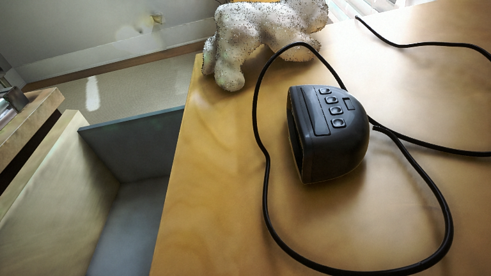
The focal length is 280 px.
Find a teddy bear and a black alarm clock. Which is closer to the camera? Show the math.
Teddy bear: pixel (230, 34), depth ≈ 33.9 cm
Black alarm clock: pixel (341, 136), depth ≈ 21.2 cm
Comparison: 21.2 < 33.9
Answer: black alarm clock
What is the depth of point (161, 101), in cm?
190.2
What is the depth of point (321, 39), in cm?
41.5
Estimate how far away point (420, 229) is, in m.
0.186
